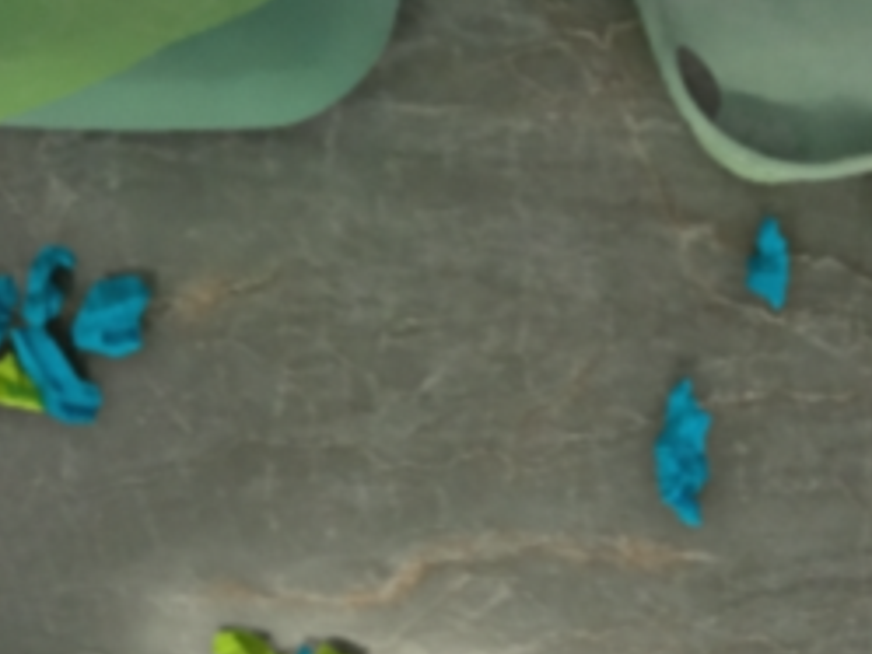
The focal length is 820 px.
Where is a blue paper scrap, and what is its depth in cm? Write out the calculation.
Position in the image: (691, 473)
Endpoints: (677, 510), (686, 381)
Size in the image = √((686 - 677)² + (510 - 381)²) = 129 px
Real size ≈ 3.8 cm
Depth = focal length · real size / size in the image = 820 · 3.8 / 129 = 24.2 cm
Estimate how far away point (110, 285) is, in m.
0.240
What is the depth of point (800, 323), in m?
0.245
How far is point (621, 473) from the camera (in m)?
0.251
